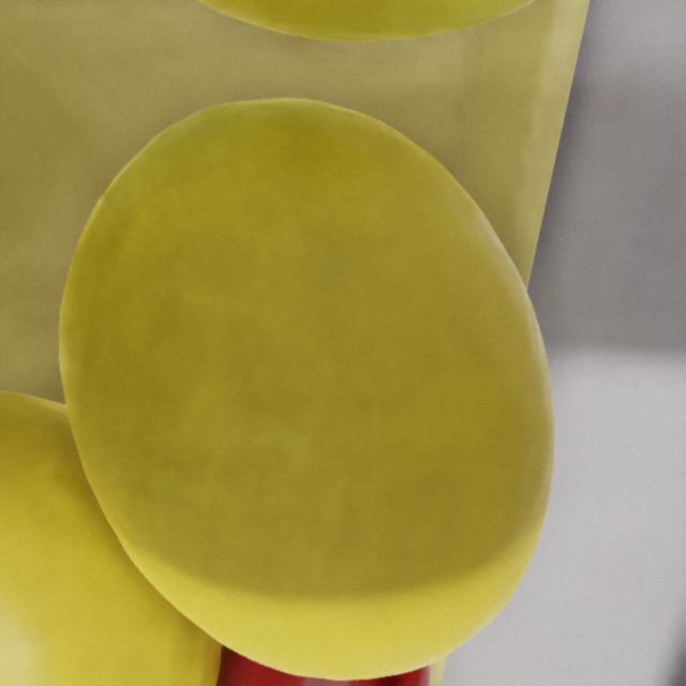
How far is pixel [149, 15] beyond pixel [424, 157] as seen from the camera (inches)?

1 in

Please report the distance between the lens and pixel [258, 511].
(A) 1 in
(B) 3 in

B

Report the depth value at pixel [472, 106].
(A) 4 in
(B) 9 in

A

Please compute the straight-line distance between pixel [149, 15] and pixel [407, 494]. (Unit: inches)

3 in

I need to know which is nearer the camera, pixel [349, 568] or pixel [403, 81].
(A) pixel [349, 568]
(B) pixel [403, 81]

A

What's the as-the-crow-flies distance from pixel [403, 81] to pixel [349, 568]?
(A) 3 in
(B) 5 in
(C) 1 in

A

